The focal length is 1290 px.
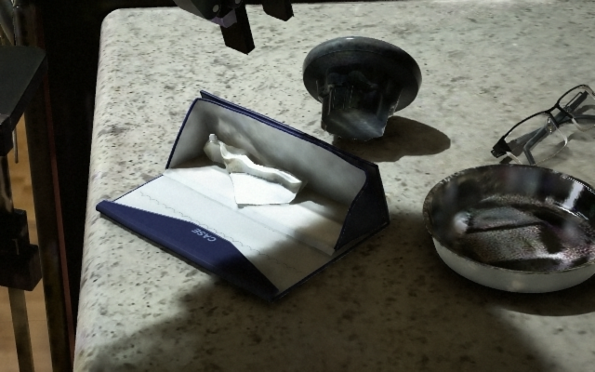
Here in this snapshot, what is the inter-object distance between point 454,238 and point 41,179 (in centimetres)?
57.2

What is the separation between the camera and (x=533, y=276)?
82.0 cm

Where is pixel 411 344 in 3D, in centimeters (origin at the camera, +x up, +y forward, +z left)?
(-9.7, 79.5, -7.0)

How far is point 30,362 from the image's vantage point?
1.087 m

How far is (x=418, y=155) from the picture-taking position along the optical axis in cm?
99.2

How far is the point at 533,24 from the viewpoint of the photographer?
1199 millimetres

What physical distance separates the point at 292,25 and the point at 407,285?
1.356 feet

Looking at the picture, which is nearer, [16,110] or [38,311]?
[16,110]

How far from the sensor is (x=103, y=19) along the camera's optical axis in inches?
48.52

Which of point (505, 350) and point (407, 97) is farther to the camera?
point (407, 97)

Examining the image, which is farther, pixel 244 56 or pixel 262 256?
pixel 244 56

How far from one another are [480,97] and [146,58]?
0.292m

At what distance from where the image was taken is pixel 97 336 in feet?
2.624

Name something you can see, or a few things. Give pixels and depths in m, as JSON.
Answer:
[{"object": "black lid", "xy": [378, 77], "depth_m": 0.974}, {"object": "navy glasses case", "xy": [298, 241], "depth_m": 0.885}, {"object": "shallow metal bowl", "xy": [541, 208], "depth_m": 0.918}]

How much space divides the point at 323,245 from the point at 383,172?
119 mm

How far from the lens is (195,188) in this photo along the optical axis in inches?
37.01

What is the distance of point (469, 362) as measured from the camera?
78.1 cm

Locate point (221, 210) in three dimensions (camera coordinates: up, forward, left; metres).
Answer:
(-0.017, 0.917, 0.054)
